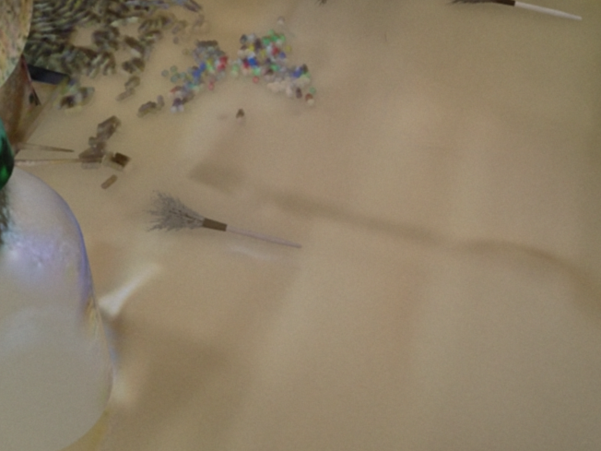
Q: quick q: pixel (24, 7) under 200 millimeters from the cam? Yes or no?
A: no
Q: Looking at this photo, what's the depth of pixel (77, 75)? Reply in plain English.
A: Measured from the camera, pixel (77, 75) is 451 millimeters away.
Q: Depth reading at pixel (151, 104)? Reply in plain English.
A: From the viewpoint of this photo, pixel (151, 104) is 438 millimeters away.
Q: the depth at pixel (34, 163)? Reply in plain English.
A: The estimated depth of pixel (34, 163) from the camera is 403 millimeters.
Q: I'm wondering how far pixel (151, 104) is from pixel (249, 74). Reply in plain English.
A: The actual distance between pixel (249, 74) and pixel (151, 104) is close to 63 millimeters.
